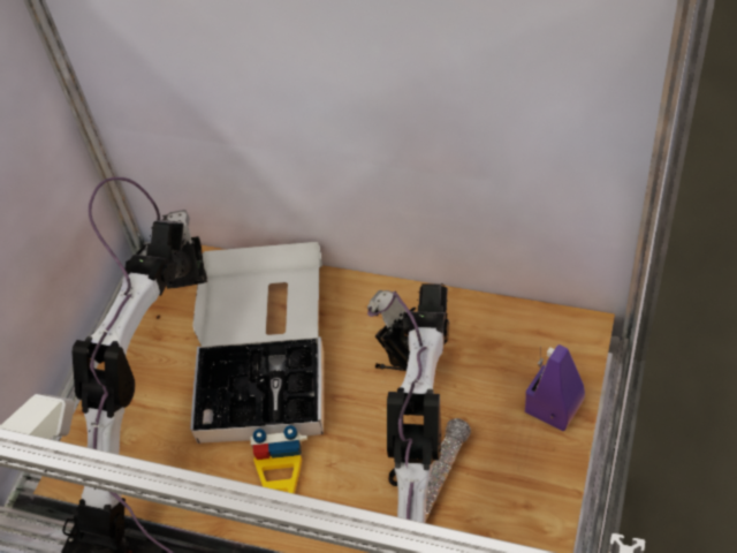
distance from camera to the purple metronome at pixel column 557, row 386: 2.10 m
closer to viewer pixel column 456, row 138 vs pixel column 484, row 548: pixel column 484, row 548
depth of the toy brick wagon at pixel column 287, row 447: 2.18 m
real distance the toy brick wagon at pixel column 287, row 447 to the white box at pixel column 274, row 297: 0.38 m
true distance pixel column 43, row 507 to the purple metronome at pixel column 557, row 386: 1.09 m
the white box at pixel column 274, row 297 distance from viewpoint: 2.41 m
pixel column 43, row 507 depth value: 2.21 m
